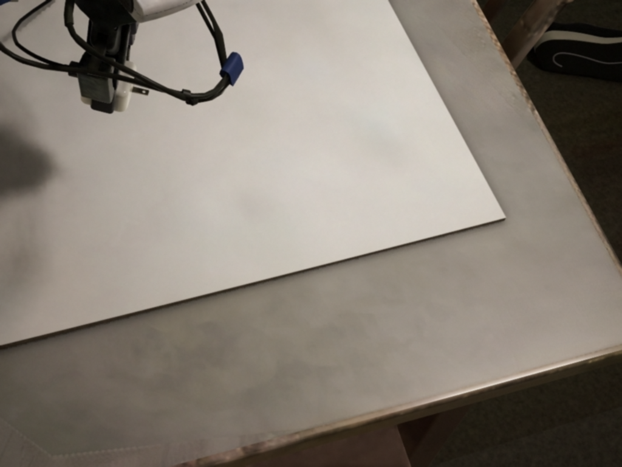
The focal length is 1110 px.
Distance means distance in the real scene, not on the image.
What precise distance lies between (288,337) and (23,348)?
248mm

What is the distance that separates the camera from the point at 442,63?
130.7 cm

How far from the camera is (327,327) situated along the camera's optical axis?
109.2 cm

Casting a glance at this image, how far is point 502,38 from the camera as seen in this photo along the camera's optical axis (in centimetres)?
241.5

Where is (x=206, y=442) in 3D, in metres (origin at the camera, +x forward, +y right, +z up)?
(1.007, -0.095, -0.190)

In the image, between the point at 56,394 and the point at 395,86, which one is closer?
the point at 56,394

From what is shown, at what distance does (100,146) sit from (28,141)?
2.85 inches

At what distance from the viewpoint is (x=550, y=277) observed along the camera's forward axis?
1.169 m

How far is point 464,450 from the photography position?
1877 millimetres

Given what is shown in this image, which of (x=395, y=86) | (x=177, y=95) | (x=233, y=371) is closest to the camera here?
(x=177, y=95)

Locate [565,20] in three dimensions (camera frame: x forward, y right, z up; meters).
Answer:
(2.476, 0.566, 0.473)

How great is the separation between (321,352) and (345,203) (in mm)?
175

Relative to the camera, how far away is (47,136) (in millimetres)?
1148

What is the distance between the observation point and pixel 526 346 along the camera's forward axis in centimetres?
111.8

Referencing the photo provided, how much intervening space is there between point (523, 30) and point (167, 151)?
50.8 cm

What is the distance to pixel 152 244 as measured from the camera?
110.0 centimetres

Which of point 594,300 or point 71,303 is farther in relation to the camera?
point 594,300
